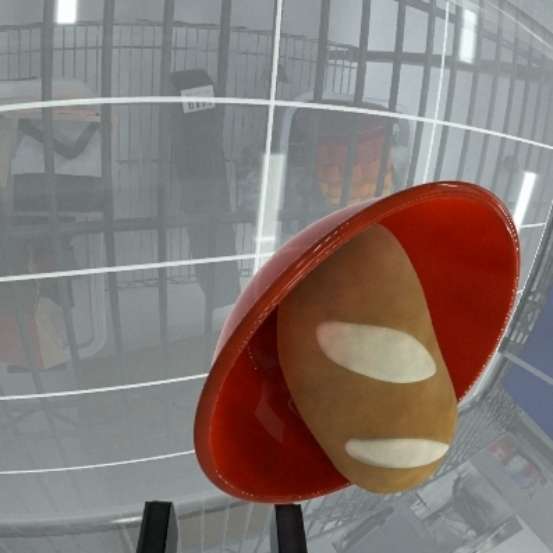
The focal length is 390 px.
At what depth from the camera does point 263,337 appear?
0.584ft

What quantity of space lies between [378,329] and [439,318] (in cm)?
9.3

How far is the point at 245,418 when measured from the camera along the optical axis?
0.566 ft

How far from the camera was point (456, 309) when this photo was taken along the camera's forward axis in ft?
0.634

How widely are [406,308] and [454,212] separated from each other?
0.048 m

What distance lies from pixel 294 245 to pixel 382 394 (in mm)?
61

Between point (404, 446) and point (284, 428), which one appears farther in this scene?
point (284, 428)

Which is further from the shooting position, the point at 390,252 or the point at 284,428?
the point at 284,428

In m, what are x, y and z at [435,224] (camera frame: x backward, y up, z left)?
(-0.163, 0.022, -0.071)

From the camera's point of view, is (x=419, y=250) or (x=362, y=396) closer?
(x=362, y=396)

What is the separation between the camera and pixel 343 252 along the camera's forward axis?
0.130 meters

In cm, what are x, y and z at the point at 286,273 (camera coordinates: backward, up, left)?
(-9.8, 0.1, -0.2)

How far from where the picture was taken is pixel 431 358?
0.449 feet

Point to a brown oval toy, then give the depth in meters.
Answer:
(404, 424), 0.136 meters

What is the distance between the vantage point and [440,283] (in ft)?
0.629

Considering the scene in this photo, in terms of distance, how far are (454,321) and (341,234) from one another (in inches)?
5.09

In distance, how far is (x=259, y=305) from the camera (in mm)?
99

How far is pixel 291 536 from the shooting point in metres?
0.086
